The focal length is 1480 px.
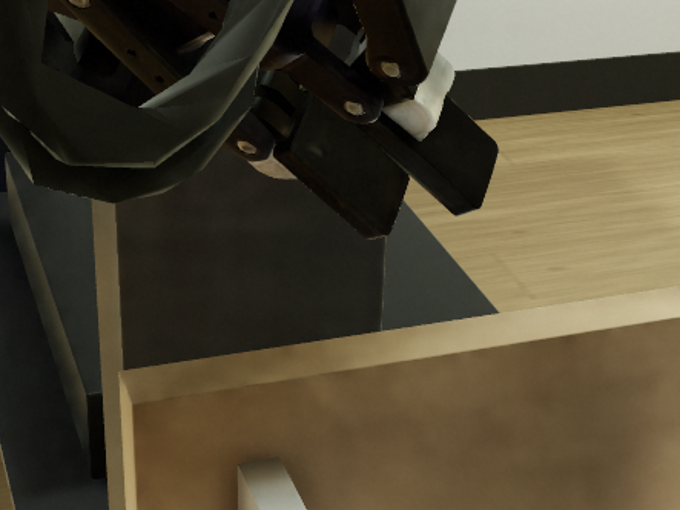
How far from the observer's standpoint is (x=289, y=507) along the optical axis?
0.40 metres

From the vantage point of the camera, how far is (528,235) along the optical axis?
2.35 meters

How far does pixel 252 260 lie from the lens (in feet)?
1.99

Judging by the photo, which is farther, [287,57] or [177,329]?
[177,329]

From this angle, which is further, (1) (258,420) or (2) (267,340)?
(2) (267,340)

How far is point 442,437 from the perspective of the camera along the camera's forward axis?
435 millimetres

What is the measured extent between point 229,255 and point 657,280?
171.0 centimetres

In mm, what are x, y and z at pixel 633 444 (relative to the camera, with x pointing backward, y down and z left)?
(-462, 60, -92)

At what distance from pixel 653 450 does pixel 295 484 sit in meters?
0.12

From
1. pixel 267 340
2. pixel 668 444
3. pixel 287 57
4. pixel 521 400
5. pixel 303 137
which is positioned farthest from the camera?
pixel 267 340

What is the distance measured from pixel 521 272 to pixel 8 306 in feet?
3.30

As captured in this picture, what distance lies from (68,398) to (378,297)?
0.69 meters

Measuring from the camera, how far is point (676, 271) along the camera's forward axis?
225.8 cm

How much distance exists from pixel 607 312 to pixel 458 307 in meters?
0.83

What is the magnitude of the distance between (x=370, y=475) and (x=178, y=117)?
1.049 feet

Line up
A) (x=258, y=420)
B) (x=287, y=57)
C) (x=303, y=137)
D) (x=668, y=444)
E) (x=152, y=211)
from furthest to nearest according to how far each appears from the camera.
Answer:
(x=152, y=211) → (x=668, y=444) → (x=258, y=420) → (x=303, y=137) → (x=287, y=57)

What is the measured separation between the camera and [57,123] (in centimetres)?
10.7

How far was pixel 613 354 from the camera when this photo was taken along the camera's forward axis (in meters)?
0.44

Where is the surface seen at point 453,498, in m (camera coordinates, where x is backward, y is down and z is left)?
(-0.447, 0.074, -0.034)

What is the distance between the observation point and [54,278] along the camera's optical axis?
1.31 m

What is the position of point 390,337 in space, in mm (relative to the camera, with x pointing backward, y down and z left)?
(-430, 24, -15)

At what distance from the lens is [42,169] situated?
11.0 cm

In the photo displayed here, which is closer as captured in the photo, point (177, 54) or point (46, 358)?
point (177, 54)
